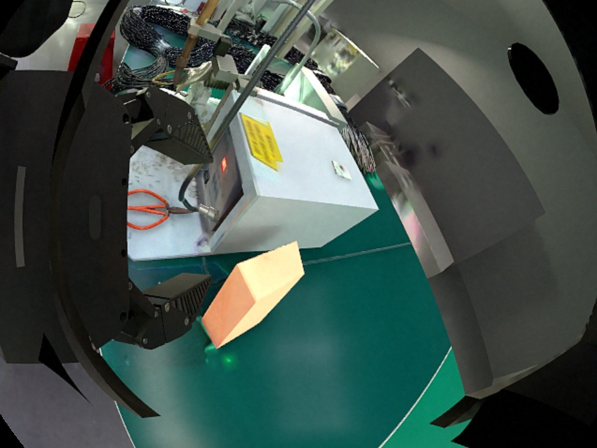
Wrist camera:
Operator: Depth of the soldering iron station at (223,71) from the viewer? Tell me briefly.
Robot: 29.3 centimeters.
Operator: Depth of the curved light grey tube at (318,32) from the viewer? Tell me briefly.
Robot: 34.0 centimeters.
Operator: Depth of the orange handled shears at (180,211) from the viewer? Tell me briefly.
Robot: 33.0 centimeters.
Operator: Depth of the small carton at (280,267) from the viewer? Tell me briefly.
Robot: 27.8 centimeters.
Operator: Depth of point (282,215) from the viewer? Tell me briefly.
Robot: 29.9 centimeters.
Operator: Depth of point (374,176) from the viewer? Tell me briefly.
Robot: 89.6 centimeters.
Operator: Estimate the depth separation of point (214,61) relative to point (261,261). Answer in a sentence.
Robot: I'd say 4.0 centimeters.
